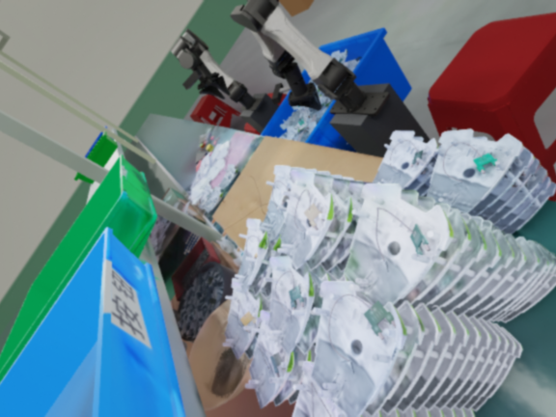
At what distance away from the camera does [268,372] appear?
434 millimetres

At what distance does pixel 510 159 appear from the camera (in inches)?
15.50

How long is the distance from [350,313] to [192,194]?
1.208m

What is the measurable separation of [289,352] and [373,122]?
0.698m

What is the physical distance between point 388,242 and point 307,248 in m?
0.101

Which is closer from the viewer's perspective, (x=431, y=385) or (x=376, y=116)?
(x=431, y=385)

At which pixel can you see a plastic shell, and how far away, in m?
[375, 279], 0.309 m

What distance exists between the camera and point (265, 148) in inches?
46.95

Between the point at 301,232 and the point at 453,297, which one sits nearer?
the point at 453,297

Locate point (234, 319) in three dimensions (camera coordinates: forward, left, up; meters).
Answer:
(0.538, 0.078, -0.194)

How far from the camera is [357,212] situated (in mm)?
321

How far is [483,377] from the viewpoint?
1.218ft

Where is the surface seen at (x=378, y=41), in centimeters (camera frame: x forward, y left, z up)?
(112.9, -35.9, 59.9)

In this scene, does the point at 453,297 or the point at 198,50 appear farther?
the point at 198,50

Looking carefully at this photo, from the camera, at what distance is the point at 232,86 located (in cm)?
147.2

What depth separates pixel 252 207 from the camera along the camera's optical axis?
41.12 inches

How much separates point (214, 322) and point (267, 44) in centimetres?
80.8

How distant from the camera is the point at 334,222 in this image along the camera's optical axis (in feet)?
1.266
